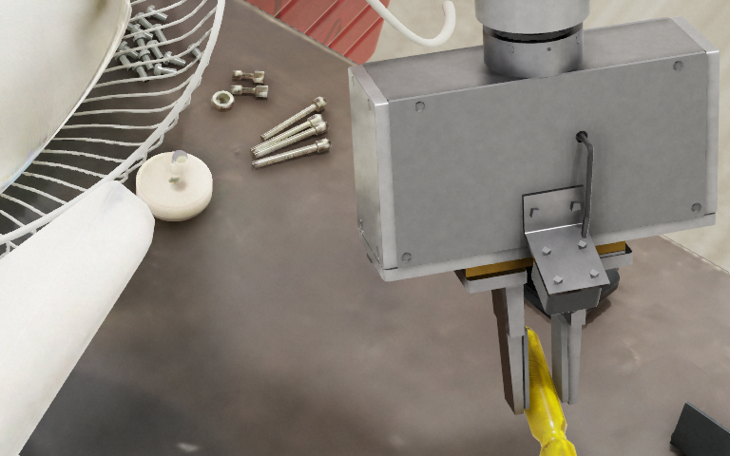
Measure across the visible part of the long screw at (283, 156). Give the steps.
True size ≈ 4.6 cm
Opposite edges: (252, 165), (330, 143)
Size in pixels = √((330 − 252)² + (165 − 143)²) = 81 px
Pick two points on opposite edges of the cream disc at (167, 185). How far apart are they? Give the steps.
True size ≈ 4.1 cm
Opposite edges: (136, 185), (211, 185)
Size in pixels = 211 − 136 = 75 px
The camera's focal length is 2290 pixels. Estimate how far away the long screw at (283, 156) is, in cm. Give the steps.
Depth = focal length × true size ÷ size in pixels = 2290 × 4.6 ÷ 81 = 130.0 cm
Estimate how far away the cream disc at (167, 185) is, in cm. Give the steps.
Depth = focal length × true size ÷ size in pixels = 2290 × 4.1 ÷ 75 = 125.2 cm
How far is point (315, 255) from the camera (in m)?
1.225
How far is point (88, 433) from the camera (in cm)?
114.6
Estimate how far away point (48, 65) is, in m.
1.195
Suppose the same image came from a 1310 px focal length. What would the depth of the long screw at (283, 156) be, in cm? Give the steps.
Depth = focal length × true size ÷ size in pixels = 1310 × 4.6 ÷ 81 = 74.4 cm
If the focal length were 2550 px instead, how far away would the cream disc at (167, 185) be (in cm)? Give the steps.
Depth = focal length × true size ÷ size in pixels = 2550 × 4.1 ÷ 75 = 139.4 cm
